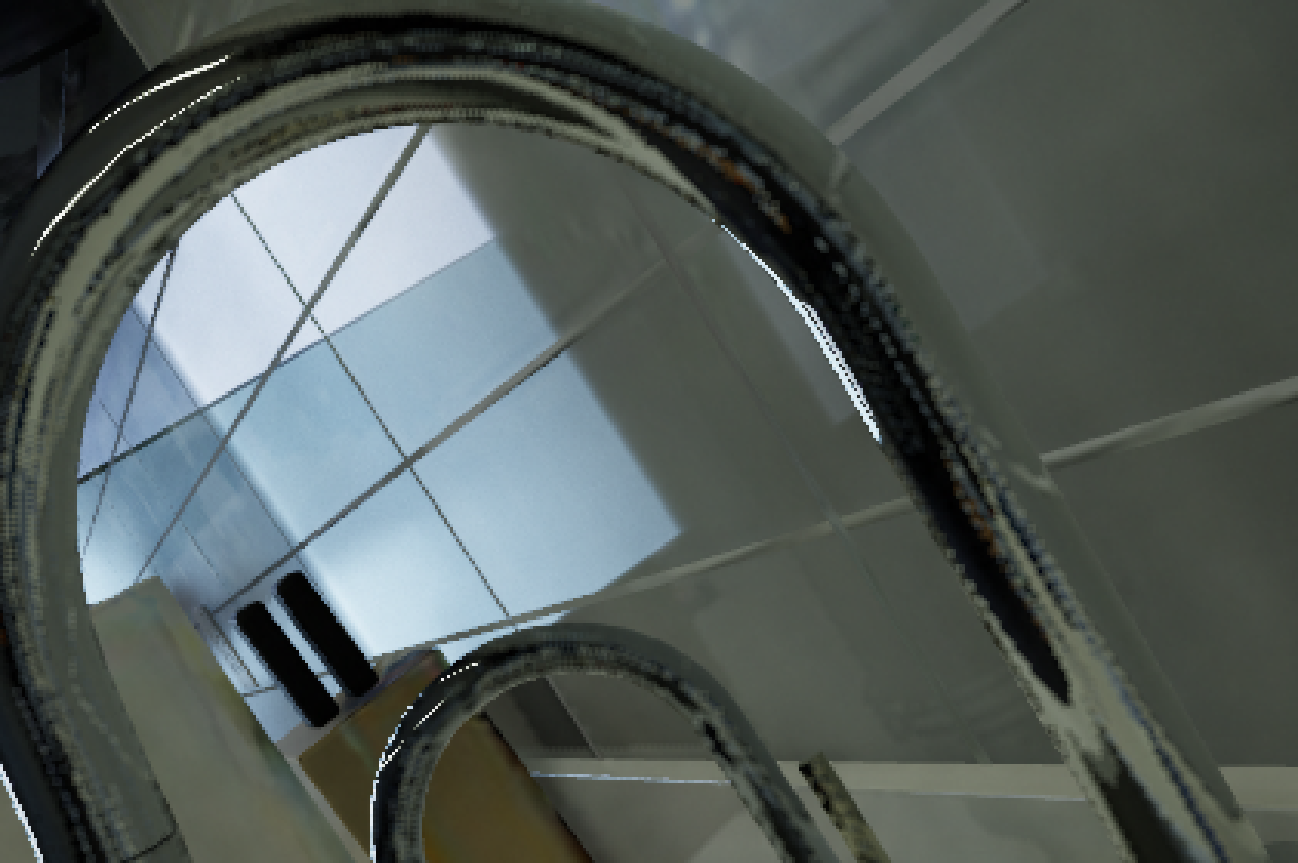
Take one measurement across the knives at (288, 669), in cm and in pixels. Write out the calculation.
True size ~ 8.8 cm
Edge pixels: (241, 607), (329, 723)
Apparent size = sqrt((329 - 241)**2 + (723 - 607)**2) = 146 px
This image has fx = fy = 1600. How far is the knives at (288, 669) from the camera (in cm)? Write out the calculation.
Depth = focal length * true size / apparent size = 1600 * 8.8 / 146 = 96.4 cm
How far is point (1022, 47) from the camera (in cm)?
35.4
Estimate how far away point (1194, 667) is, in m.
0.43
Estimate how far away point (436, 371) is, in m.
0.78
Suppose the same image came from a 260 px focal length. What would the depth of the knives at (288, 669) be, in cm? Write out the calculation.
Depth = focal length * true size / apparent size = 260 * 8.8 / 146 = 15.7 cm
